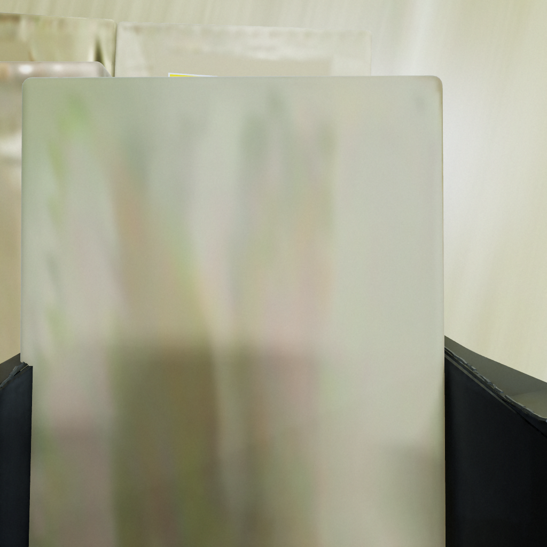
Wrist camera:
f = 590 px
Q: how about the point at <360, 344>, is it farther than 300 mm from the camera
Answer yes or no.
A: No
Q: Give an estimate of the distance between the point at <0, 355> and the point at <99, 482>.
A: Best guess: 113 mm.
Q: Give me the depth of the point at <415, 485>.
A: The depth is 109 mm.
Q: Could you work out the distance between the point at <130, 192> and the point at <294, 93>?
A: Close to 36 mm.
Q: State how much farther from the camera the point at <0, 355> is than the point at <319, 253>.
A: Roughly 94 mm farther from the camera.
Q: Tell me how far into the scene the point at <99, 482> sits, measured from the camera.
A: 109 mm from the camera.
Q: How far would I have to move to get from the point at <360, 344> to the point at <415, 485> in a straight line?
A: About 28 mm apart.
